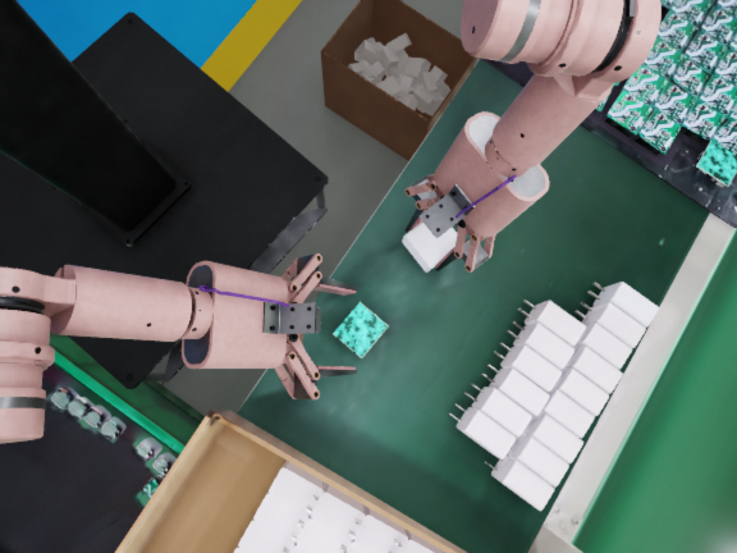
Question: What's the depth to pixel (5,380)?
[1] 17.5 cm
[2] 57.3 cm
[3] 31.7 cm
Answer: 3

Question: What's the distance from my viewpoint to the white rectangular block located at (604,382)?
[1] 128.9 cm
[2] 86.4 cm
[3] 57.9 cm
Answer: 3

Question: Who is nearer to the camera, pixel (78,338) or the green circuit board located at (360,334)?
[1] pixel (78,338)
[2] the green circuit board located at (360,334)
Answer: 2

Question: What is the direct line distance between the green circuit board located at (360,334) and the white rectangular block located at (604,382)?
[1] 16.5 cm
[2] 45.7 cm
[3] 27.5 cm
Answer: 3

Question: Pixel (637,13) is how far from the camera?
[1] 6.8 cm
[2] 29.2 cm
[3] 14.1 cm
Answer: 2

